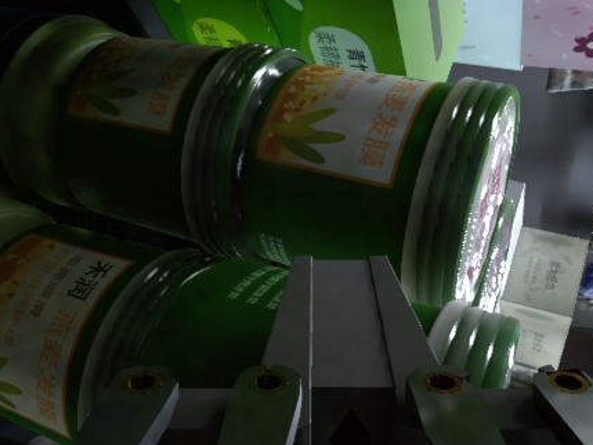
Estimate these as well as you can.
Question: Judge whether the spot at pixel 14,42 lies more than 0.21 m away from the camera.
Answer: Yes

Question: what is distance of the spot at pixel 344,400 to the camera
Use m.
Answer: It's about 0.109 m away.

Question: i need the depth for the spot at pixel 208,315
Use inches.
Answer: That's 7.0 in.

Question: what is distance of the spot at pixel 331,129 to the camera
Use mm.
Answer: 246 mm from the camera.

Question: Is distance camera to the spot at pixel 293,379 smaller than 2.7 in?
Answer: No

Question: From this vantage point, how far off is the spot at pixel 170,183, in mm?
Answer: Maybe 271 mm.

